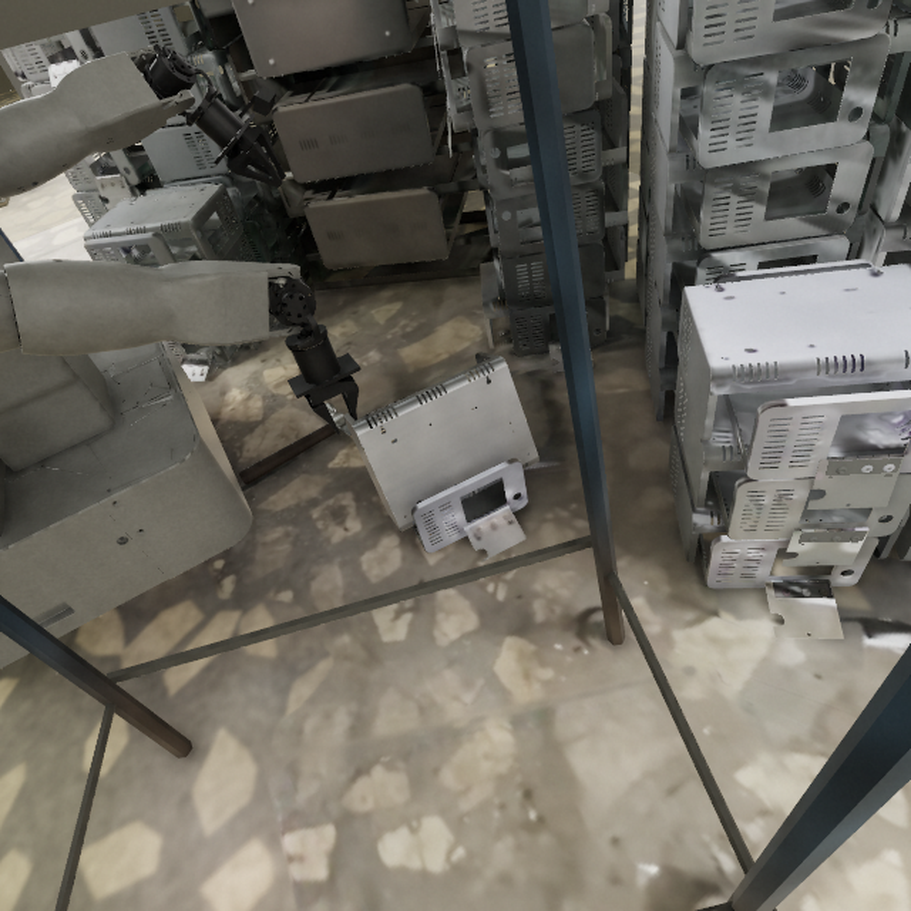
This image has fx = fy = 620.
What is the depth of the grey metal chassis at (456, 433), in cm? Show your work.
Real size ≈ 25.9 cm
Endpoints: (370, 474), (520, 404)
Apparent size = √((520 − 370)² + (474 − 404)²) = 166 px
Distance from the camera = focal length × real size / apparent size = 620 × 25.9 / 166 = 96.7 cm
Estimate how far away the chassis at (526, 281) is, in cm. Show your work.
Real size ≈ 10.7 cm
Endpoints: (522, 254), (530, 307)
Apparent size = √((530 − 522)² + (307 − 254)²) = 54 px
Distance from the camera = focal length × real size / apparent size = 620 × 10.7 / 54 = 122.9 cm
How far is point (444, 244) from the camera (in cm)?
141.2
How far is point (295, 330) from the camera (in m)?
0.86
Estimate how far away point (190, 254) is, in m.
1.40
